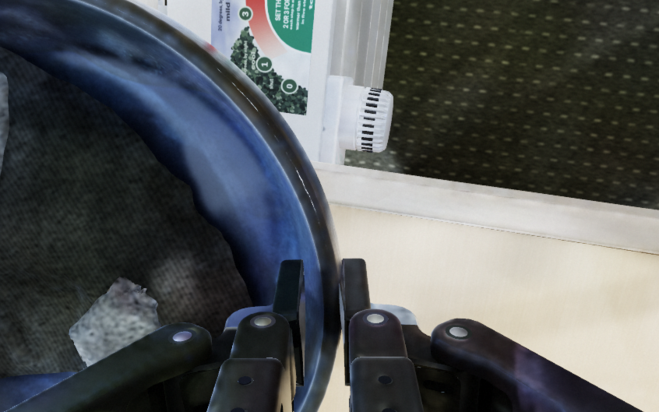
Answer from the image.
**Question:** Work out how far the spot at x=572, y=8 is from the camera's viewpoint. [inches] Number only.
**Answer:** 35.9

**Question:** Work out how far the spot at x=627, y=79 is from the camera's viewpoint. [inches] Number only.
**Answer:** 36.6

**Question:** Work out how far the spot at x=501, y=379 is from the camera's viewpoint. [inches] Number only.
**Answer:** 4.5

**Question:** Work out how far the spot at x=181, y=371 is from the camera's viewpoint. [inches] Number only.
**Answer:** 4.8

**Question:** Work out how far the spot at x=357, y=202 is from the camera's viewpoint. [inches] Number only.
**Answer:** 13.6

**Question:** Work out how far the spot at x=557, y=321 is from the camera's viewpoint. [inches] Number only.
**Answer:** 13.6

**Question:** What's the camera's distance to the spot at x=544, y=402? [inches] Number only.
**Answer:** 4.1

